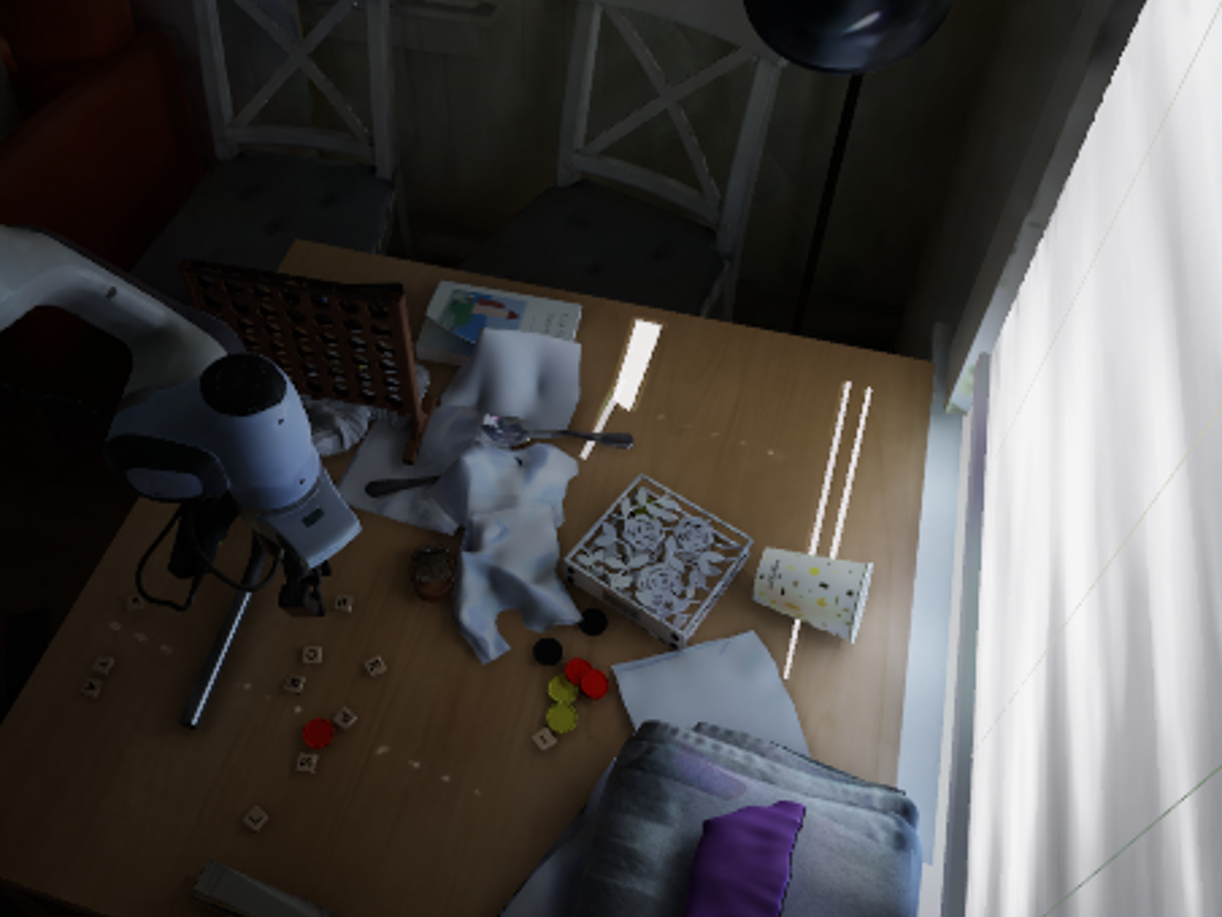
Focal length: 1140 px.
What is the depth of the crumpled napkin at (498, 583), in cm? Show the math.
Actual size: about 11.8 cm
Edge pixels: (452, 596), (554, 569)
Size in the image = sqrt((554 - 452)^2 + (596 - 569)^2) = 106 px
Depth = focal length * actual size / size in the image = 1140 * 11.8 / 106 = 126.9 cm
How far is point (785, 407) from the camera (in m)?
1.42
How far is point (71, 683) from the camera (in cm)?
122.7
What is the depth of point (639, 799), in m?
1.02
